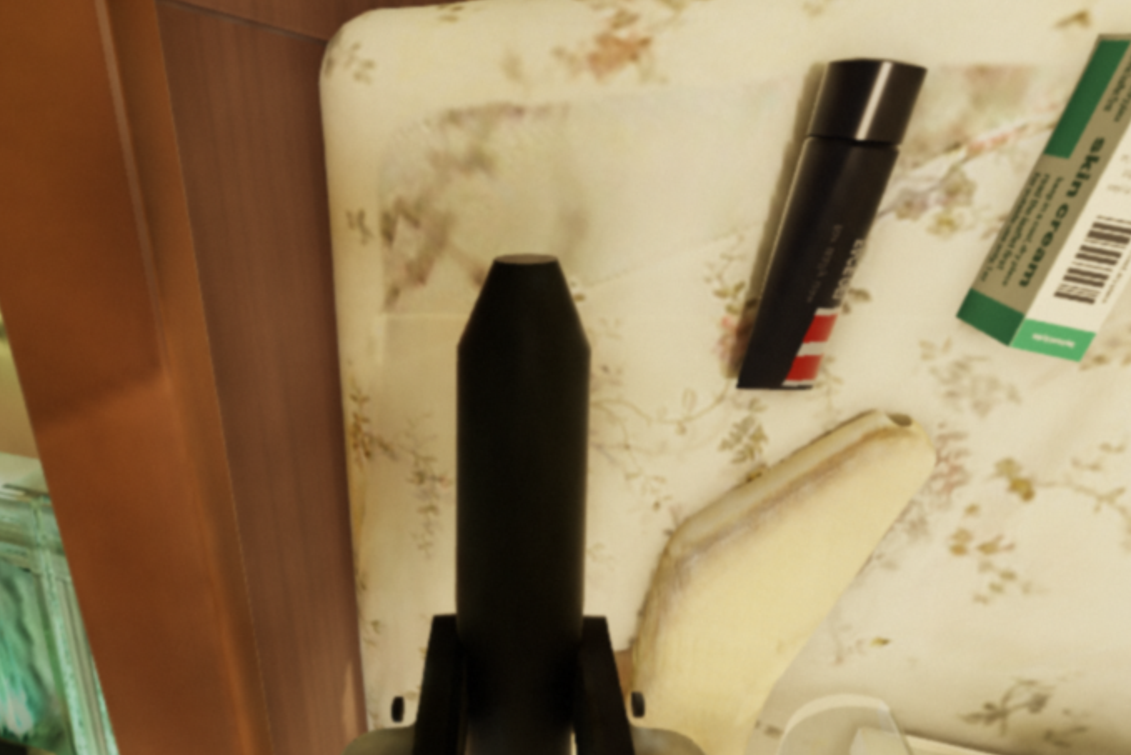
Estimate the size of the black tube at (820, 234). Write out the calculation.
Real span ≈ 12.4 cm
Edge pixels: (769, 389), (880, 58)
Span in pixels = √((880 - 769)² + (389 - 58)²) = 349 px
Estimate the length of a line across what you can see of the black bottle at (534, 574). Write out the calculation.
Real span ≈ 2.3 cm
Edge pixels: (454, 574), (584, 575)
Span in pixels = √((584 - 454)² + (575 - 574)²) = 130 px
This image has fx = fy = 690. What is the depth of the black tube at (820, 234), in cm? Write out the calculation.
Distance from the camera = focal length × real span / span in pixels = 690 × 12.4 / 349 = 24.5 cm
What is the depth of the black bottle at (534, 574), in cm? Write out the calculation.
Distance from the camera = focal length × real span / span in pixels = 690 × 2.3 / 130 = 12.2 cm
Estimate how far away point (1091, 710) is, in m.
0.332
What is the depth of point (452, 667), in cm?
12.5
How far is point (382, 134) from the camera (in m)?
0.301
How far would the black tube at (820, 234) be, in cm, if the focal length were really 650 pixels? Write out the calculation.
Distance from the camera = focal length × real span / span in pixels = 650 × 12.4 / 349 = 23.1 cm
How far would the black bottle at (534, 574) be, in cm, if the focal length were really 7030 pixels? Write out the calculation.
Distance from the camera = focal length × real span / span in pixels = 7030 × 2.3 / 130 = 124.4 cm
